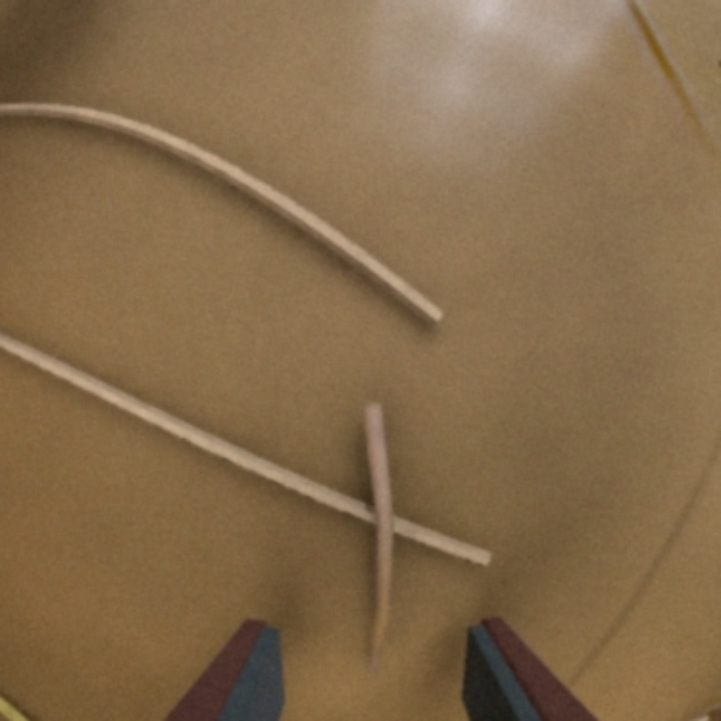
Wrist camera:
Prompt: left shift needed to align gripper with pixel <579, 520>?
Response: no

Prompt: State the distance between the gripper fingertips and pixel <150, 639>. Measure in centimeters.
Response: 6.0 centimetres

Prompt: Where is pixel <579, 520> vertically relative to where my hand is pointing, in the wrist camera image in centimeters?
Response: up: 2.8 centimetres

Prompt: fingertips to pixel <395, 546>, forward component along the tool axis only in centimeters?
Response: 0.7 centimetres

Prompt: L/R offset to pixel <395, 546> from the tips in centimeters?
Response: right: 0.4 centimetres

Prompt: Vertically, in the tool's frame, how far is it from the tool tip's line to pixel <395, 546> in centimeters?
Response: up: 2.5 centimetres

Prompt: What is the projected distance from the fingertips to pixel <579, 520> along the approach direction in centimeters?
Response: 0.6 centimetres

